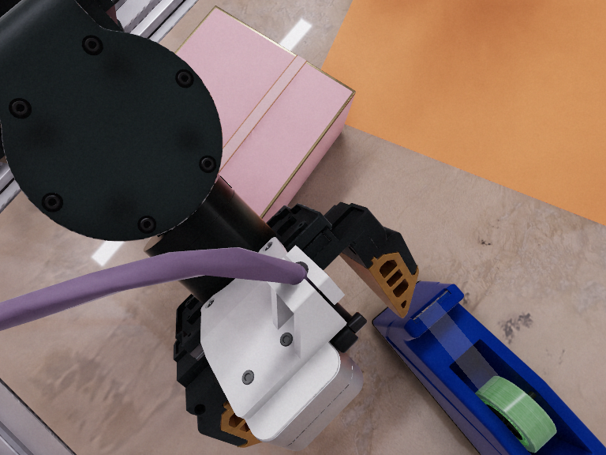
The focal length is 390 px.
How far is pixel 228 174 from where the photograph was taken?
0.291 meters

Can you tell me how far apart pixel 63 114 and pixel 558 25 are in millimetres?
488

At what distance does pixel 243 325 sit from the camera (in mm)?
157

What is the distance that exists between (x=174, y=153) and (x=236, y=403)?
0.300 feet

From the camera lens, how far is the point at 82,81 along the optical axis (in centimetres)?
9.7

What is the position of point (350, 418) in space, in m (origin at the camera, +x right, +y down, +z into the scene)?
(0.038, 0.156, 0.325)

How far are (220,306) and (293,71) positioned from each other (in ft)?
0.704

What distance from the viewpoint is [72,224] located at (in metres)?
0.098

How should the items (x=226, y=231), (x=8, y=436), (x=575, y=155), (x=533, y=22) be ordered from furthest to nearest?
(x=533, y=22), (x=575, y=155), (x=8, y=436), (x=226, y=231)

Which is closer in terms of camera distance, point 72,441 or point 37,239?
point 72,441

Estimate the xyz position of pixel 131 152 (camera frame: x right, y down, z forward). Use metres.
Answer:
(-0.047, -0.020, 0.103)

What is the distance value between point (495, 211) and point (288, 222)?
238mm

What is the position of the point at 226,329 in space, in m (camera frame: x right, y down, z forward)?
(-0.032, 0.042, 0.160)

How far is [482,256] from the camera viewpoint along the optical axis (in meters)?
0.363

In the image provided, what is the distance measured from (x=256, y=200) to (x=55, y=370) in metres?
0.228

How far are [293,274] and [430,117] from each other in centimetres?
31.8

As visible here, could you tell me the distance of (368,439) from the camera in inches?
12.69

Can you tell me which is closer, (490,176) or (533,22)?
(490,176)

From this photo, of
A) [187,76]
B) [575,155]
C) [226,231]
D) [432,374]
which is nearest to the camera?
[187,76]

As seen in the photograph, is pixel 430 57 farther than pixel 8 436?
Yes

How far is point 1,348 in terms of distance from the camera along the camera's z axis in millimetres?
314

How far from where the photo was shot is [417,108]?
39.1 cm

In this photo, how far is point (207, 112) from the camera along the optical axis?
0.361ft
